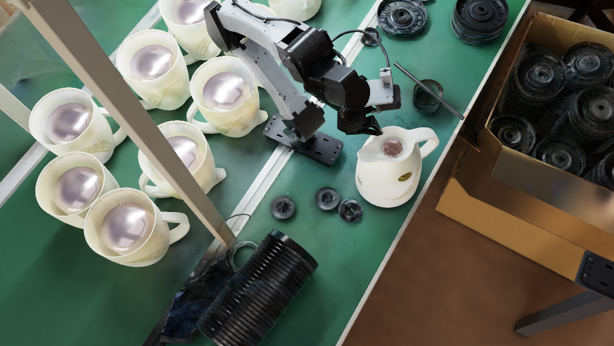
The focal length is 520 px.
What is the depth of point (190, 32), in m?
1.27
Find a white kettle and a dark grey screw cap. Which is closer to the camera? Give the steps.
White kettle: at (375, 171), depth ≈ 109.8 cm
Dark grey screw cap: at (327, 194), depth ≈ 125.0 cm
Comparison: 109.8 < 125.0
Closer to the camera: white kettle
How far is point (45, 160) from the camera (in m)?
1.35
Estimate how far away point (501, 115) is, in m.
1.46
